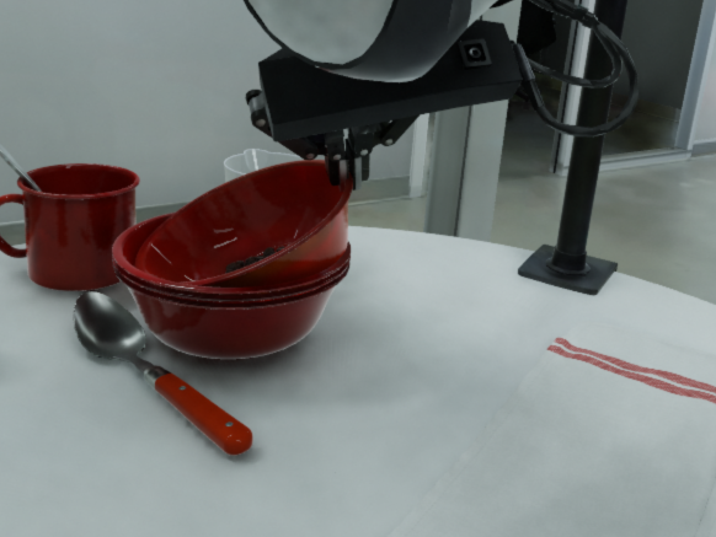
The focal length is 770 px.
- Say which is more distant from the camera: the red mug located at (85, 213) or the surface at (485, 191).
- the surface at (485, 191)
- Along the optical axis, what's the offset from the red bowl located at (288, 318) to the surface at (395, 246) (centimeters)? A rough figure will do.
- 24 centimeters
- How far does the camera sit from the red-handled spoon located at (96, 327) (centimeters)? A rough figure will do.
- 56 centimeters
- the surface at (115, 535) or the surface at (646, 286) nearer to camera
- the surface at (115, 535)
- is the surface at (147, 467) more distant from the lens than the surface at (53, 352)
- no
